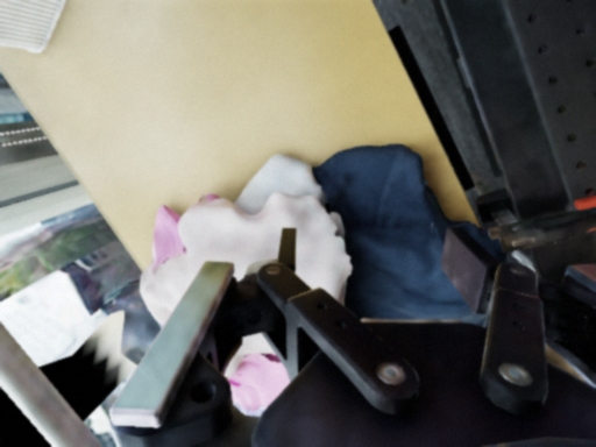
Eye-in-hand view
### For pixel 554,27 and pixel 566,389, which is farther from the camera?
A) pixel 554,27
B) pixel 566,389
A)

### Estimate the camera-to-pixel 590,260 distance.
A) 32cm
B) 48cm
A)

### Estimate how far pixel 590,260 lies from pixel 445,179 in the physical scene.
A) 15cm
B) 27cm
A)

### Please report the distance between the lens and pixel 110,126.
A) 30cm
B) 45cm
B)

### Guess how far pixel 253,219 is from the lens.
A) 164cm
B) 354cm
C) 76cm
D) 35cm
D)

